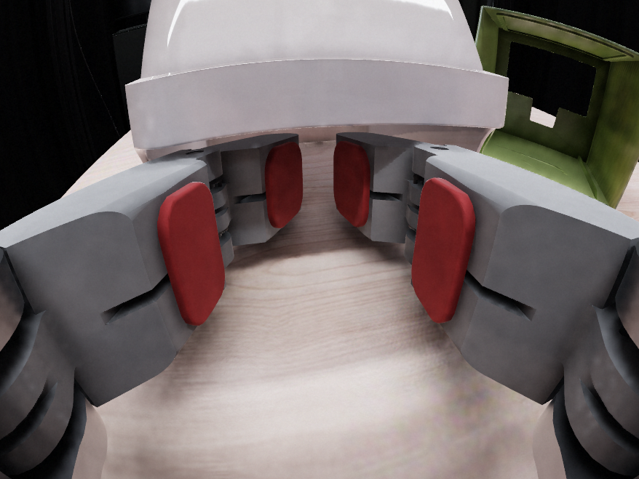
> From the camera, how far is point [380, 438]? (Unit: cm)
About 6.5 cm.
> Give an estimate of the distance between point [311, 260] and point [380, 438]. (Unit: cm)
Approximately 7.4 cm.
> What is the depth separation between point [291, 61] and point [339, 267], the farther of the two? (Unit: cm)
Point [339, 267] is farther by 5.1 cm.
